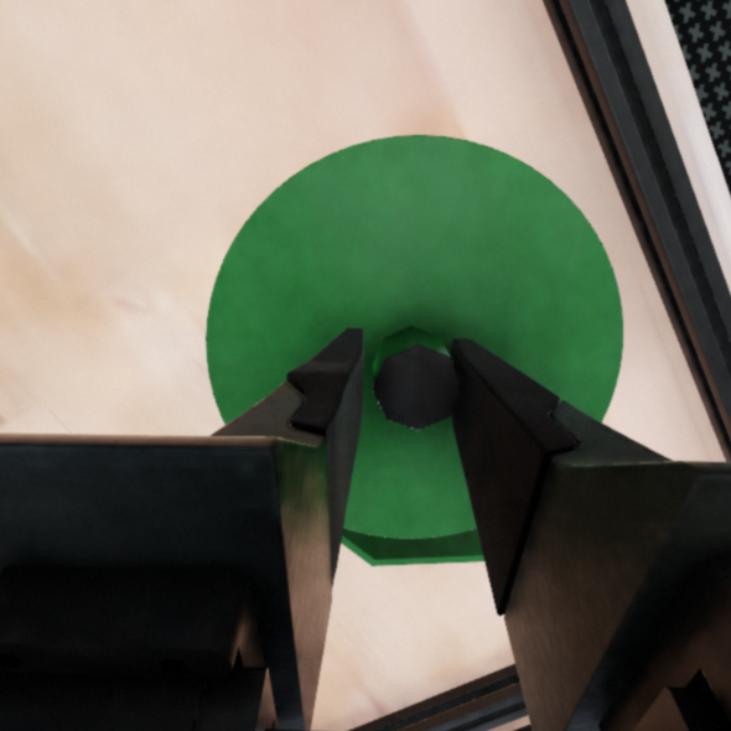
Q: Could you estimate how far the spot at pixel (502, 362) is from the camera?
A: 9.0 cm
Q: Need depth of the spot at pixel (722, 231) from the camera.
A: 22.1 cm
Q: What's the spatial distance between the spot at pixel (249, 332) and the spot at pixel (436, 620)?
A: 25.8 cm
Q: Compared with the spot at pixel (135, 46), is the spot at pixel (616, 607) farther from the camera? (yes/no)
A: no
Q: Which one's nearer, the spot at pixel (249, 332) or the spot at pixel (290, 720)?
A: the spot at pixel (290, 720)
